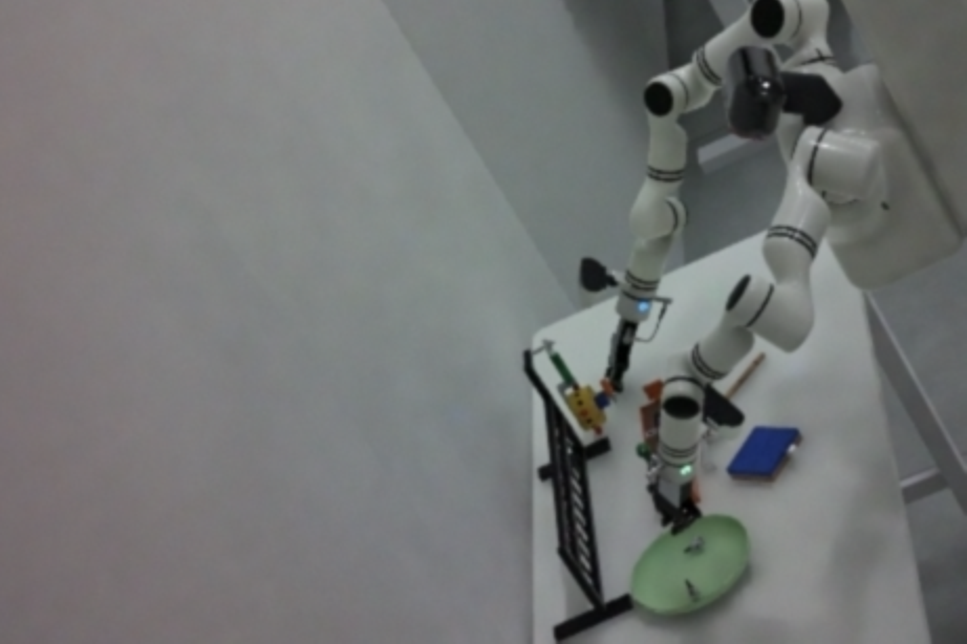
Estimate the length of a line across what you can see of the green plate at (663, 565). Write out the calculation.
True span ≈ 19.2 cm
Edge pixels: (633, 594), (748, 536)
Apparent span = √((748 − 633)² + (594 − 536)²) = 129 px
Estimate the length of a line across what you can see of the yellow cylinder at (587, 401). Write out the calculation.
True span ≈ 6.6 cm
Edge pixels: (581, 388), (599, 424)
Apparent span = √((599 − 581)² + (424 − 388)²) = 40 px
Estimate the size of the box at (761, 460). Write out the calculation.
True span ≈ 10.0 cm
Edge pixels: (748, 480), (783, 428)
Apparent span = √((783 − 748)² + (480 − 428)²) = 63 px
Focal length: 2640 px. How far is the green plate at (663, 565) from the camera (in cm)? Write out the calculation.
Distance = focal length × true span / apparent span = 2640 × 19.2 / 129 = 392.9 cm
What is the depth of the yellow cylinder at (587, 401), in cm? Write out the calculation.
Distance = focal length × true span / apparent span = 2640 × 6.6 / 40 = 435.6 cm
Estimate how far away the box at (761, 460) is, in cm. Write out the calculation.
Distance = focal length × true span / apparent span = 2640 × 10.0 / 63 = 419.0 cm
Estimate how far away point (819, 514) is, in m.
3.904
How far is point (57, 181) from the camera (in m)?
3.141
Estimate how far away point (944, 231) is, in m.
3.799
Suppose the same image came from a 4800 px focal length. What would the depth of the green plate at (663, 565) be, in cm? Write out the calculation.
Distance = focal length × true span / apparent span = 4800 × 19.2 / 129 = 714.4 cm
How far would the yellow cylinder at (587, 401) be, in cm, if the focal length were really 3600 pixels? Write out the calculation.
Distance = focal length × true span / apparent span = 3600 × 6.6 / 40 = 594.0 cm
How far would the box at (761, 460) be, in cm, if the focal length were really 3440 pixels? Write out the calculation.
Distance = focal length × true span / apparent span = 3440 × 10.0 / 63 = 546.0 cm
